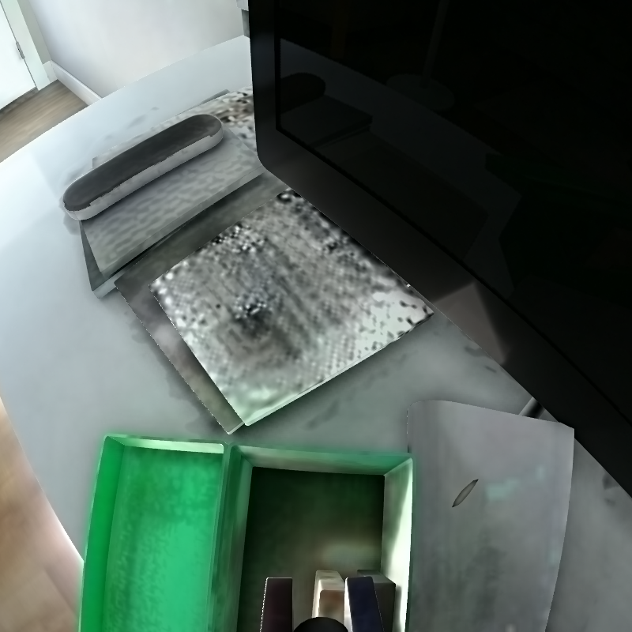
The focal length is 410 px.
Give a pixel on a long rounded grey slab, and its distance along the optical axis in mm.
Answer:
[151,160], 275 mm

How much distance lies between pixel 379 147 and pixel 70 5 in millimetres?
1414

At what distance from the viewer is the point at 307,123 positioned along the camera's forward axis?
21.1cm

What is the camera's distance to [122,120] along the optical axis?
1.244ft

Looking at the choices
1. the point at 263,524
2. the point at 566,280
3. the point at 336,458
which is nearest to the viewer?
the point at 566,280

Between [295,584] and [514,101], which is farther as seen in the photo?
[295,584]

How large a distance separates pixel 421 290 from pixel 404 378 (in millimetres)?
58

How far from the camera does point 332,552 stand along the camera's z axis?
198 mm

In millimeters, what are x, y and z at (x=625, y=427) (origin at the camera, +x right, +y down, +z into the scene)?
(148, 54, 154)

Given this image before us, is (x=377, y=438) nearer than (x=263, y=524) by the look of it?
No

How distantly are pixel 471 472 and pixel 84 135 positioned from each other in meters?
0.468

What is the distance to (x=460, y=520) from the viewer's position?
0.634 feet

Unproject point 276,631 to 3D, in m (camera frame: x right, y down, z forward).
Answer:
(-0.009, 0.072, 0.075)

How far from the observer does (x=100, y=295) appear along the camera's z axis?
0.888 feet

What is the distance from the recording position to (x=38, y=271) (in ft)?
0.934

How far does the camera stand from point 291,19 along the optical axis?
16.5 centimetres

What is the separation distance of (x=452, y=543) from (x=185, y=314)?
201 mm

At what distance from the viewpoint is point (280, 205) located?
0.928 feet
